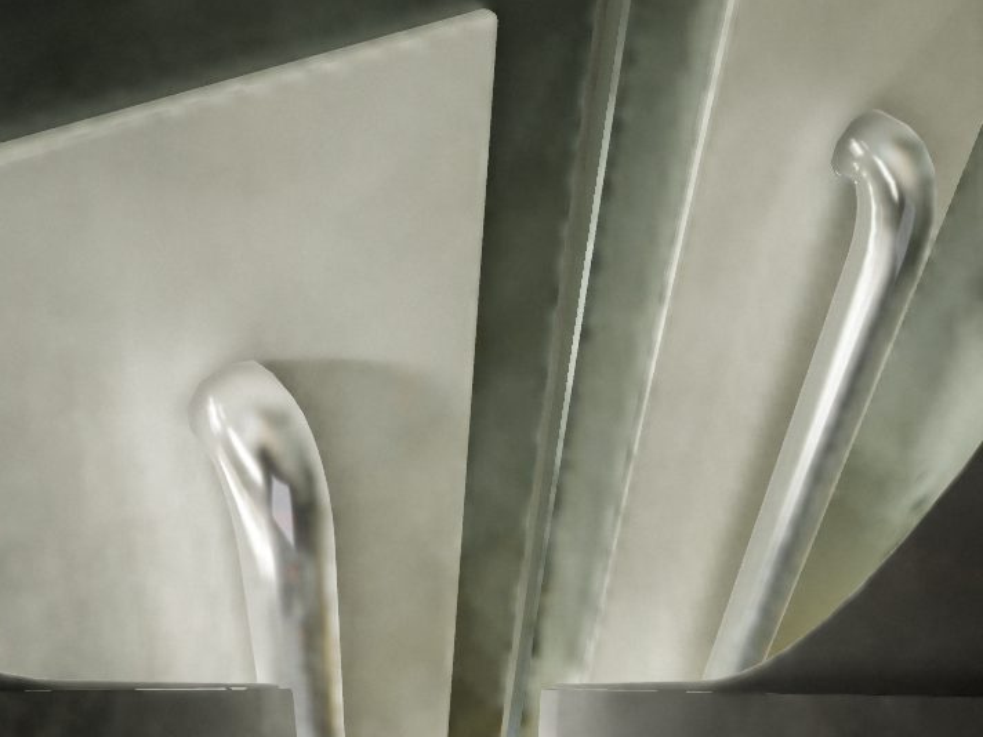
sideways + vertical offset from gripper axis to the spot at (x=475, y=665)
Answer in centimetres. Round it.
1cm to the right, then 4cm down
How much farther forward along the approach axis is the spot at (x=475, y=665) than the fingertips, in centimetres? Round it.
about 5cm
